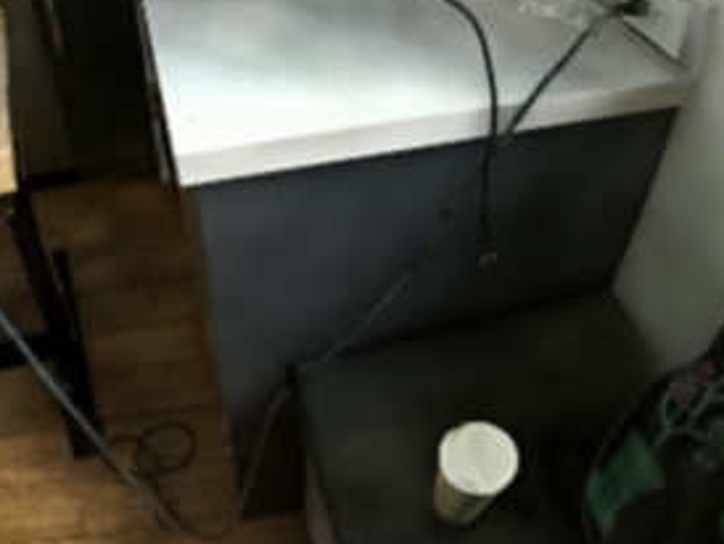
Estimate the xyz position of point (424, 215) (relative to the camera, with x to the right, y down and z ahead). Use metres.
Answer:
(0.075, -0.067, 0.823)

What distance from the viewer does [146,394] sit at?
149.8cm

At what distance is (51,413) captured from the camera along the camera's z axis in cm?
143.1

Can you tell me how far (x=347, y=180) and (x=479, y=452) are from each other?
351 millimetres

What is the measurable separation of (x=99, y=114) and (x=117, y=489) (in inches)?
40.95

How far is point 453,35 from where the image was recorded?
0.83 meters

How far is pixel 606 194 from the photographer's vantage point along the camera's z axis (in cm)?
91.7

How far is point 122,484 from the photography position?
133.5 cm

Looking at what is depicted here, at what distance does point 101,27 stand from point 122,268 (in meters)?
0.65

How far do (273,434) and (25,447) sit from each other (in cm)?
66.8

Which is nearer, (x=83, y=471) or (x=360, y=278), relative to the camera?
(x=360, y=278)

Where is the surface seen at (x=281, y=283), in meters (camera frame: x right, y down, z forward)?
(-0.098, 0.014, 0.829)

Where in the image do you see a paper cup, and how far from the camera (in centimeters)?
[461,466], 80.7 centimeters

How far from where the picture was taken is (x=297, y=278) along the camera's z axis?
83.1 cm

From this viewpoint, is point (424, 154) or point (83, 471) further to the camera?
point (83, 471)

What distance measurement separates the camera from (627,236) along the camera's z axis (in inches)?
39.73

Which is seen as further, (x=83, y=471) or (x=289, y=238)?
(x=83, y=471)

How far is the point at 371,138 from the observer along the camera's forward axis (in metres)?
0.69
